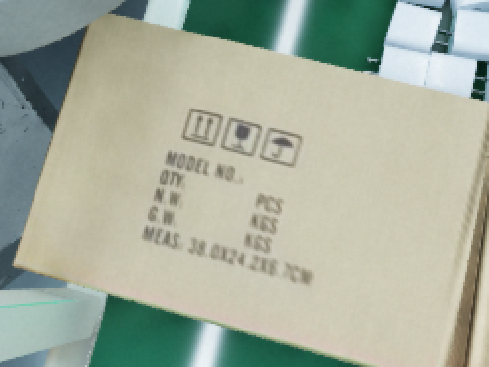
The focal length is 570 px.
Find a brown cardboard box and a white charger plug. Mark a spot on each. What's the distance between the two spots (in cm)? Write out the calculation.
Brown cardboard box: at (320, 188), depth ≈ 48.4 cm
White charger plug: at (442, 66), depth ≈ 52.6 cm
Difference across the image ≈ 16.4 cm
Depth difference = 52.6 - 48.4 = 4.2 cm
Total distance = √(difference across the image² + depth difference²) = √(16.4² + 4.2²) = 16.9 cm
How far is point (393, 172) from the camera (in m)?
0.482
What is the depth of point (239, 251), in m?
0.482
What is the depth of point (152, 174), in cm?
49.9
